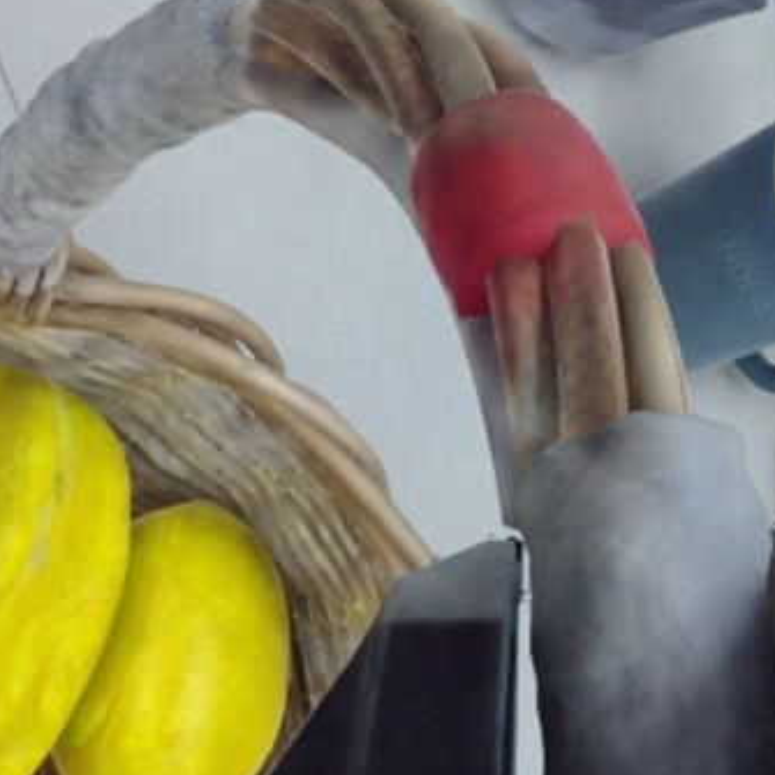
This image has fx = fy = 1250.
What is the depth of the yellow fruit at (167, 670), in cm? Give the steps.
Real size ≈ 4.2 cm
Edges: (104, 648), (284, 711)
Size in the image = √((284 - 104)² + (711 - 648)²) = 191 px
Depth = focal length · real size / size in the image = 1250 · 4.2 / 191 = 27.5 cm
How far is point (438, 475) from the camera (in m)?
0.429
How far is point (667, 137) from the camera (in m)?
0.552
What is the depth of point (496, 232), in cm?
8.7
